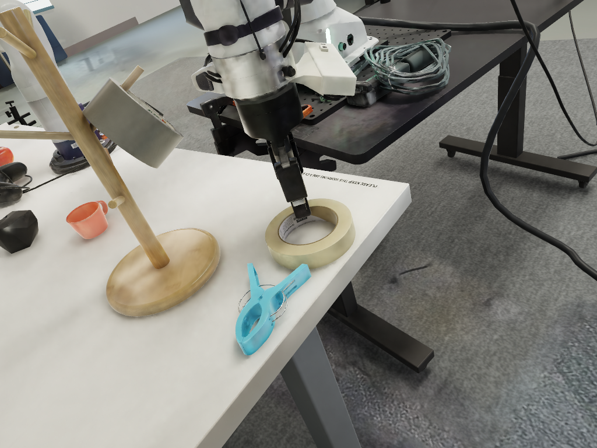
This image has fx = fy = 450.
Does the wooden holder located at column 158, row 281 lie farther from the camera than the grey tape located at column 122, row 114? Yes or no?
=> yes
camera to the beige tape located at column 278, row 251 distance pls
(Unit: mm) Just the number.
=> 553
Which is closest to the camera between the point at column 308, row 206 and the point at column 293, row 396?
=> point at column 308, row 206
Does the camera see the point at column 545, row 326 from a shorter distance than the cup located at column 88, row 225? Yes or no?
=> no
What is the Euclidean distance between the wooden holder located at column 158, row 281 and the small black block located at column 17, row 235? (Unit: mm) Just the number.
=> 357
